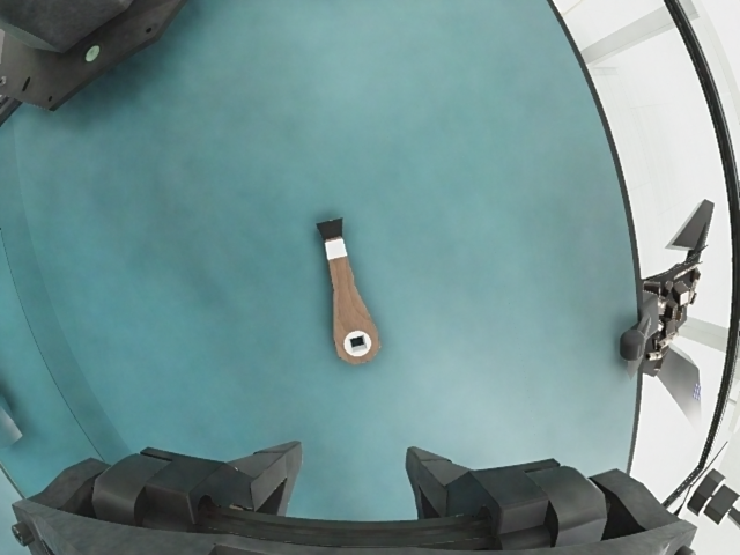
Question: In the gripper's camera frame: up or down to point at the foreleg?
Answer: Up

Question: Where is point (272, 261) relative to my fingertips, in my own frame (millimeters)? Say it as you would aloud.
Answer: Forty-seven millimetres left, ninety-seven millimetres up, thirty-two millimetres forward

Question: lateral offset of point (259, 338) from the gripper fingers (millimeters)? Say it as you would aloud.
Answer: Fifty-seven millimetres left

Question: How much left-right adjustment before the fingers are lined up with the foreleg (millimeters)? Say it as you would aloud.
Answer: Six millimetres left

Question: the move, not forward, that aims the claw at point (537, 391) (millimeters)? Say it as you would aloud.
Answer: One hundred thirty-four millimetres right, seven millimetres up

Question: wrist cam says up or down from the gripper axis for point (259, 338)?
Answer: Up

